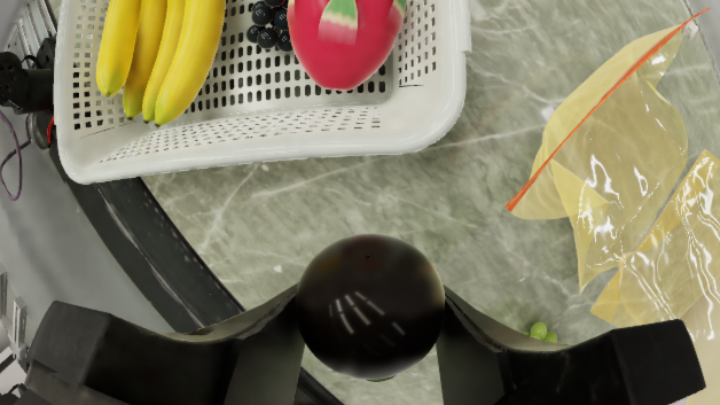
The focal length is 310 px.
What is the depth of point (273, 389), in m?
0.095
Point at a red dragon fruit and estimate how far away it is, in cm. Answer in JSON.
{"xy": [350, 30], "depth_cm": 16.7}
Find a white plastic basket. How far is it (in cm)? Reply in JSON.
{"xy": [444, 92], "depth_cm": 16.3}
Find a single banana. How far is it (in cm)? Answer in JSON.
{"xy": [124, 8], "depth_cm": 16.8}
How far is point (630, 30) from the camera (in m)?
0.203
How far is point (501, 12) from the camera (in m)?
0.220
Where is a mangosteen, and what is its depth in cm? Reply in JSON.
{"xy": [359, 320], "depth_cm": 9.9}
